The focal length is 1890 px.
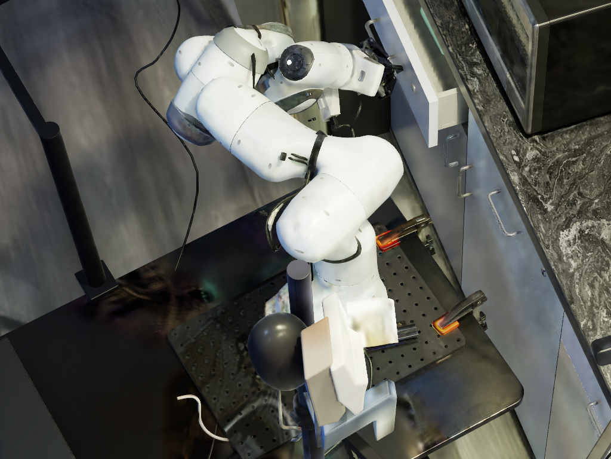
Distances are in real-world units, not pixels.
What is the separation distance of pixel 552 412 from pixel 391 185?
2.899 ft

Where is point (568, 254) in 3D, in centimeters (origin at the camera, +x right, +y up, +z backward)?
(47.7, -4.5, -341.3)

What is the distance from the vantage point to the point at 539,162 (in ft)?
11.564

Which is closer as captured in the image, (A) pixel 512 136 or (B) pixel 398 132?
(A) pixel 512 136

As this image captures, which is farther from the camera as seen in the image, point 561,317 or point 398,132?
point 398,132

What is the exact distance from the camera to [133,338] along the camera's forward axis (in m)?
3.445

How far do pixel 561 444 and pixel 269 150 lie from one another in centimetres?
106.1

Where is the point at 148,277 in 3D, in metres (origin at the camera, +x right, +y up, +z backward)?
(-0.293, -0.088, -3.512)

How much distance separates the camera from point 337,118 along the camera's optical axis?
445.6 cm

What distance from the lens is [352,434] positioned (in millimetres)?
2910

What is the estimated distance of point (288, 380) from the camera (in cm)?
266.8

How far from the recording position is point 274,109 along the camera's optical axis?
3124 mm

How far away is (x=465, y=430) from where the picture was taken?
10.835 feet

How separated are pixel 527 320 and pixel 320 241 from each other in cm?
85.7

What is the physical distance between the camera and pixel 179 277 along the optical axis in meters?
3.508

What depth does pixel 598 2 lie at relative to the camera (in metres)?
3.282

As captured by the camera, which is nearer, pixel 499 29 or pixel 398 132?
pixel 499 29

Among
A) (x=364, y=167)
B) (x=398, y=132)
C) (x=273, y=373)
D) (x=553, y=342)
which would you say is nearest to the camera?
(x=273, y=373)

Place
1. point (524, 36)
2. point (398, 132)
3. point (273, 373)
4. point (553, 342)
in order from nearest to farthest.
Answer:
point (273, 373)
point (524, 36)
point (553, 342)
point (398, 132)

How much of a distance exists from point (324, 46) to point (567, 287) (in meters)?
0.649

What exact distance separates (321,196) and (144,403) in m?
0.580

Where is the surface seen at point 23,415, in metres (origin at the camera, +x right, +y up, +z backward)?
(-0.489, -0.322, -3.272)

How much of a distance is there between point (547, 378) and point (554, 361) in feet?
0.330
